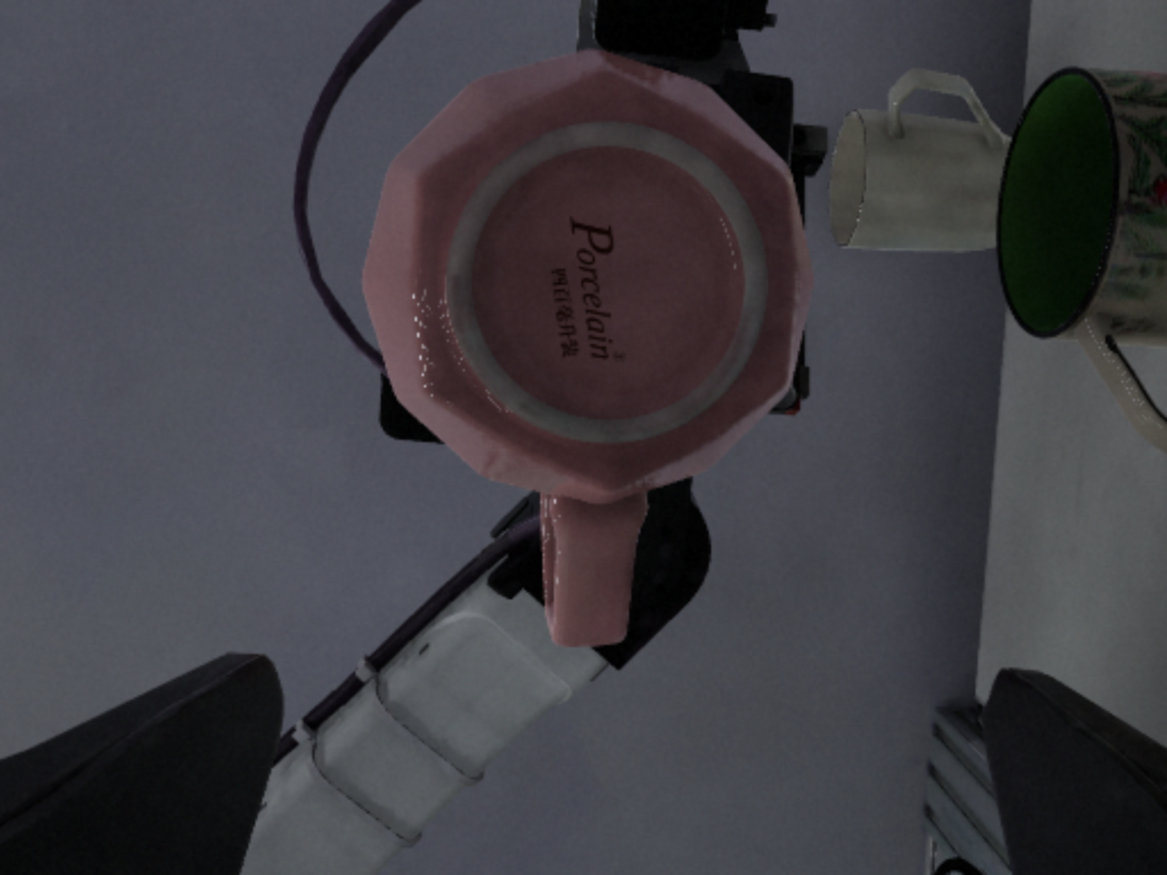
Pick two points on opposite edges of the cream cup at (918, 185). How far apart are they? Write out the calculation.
Real size ~ 10.7 cm
Edges: (914, 250), (926, 70)
Size in pixels = sqrt((926 - 914)**2 + (250 - 70)**2) = 180 px
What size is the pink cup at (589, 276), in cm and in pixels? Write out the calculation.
Real size ~ 7.3 cm
Edges: (466, 86), (711, 466)
Size in pixels = sqrt((711 - 466)**2 + (466 - 86)**2) = 452 px
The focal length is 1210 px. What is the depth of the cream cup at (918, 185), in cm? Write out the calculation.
Depth = focal length * real size / size in pixels = 1210 * 10.7 / 180 = 71.9 cm
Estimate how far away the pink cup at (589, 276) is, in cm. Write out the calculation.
Depth = focal length * real size / size in pixels = 1210 * 7.3 / 452 = 19.5 cm
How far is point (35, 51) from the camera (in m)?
0.739
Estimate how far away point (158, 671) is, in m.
0.788
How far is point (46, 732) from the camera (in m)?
0.783
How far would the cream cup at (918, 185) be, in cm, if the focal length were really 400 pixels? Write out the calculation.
Depth = focal length * real size / size in pixels = 400 * 10.7 / 180 = 23.8 cm
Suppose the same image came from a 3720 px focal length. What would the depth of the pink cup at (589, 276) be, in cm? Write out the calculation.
Depth = focal length * real size / size in pixels = 3720 * 7.3 / 452 = 60.1 cm
